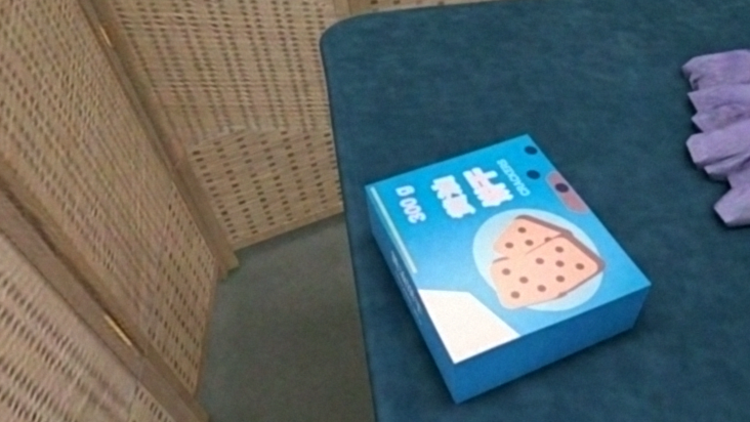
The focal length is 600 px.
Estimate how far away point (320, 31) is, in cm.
106.9
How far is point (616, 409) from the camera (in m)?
0.38
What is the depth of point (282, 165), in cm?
123.7
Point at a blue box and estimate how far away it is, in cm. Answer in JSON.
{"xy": [534, 269], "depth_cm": 39.1}
